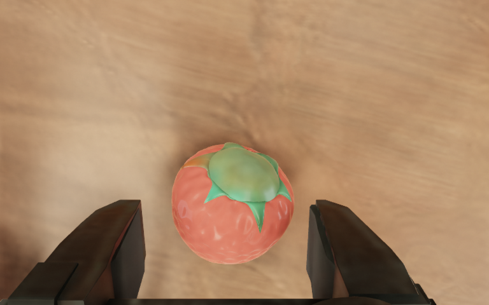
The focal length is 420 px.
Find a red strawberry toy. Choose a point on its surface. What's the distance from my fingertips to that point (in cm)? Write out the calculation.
Where the fingertips would meet: pixel (225, 230), depth ≈ 13.4 cm
Red strawberry toy: pixel (239, 181), depth ≈ 12.2 cm
Ahead = object depth − fingertip depth = 12.2 − 13.4 = -1.2 cm
Right of the fingertips ≈ 0.5 cm
Down from the fingertips ≈ -1.6 cm
Distance = √(ahead² + right² + down²) = √((-1.2)² + 0.5² + (-1.6)²) = 2.1 cm
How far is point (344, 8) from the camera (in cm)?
13.6
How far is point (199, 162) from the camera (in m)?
0.13
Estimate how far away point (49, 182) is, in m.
0.16
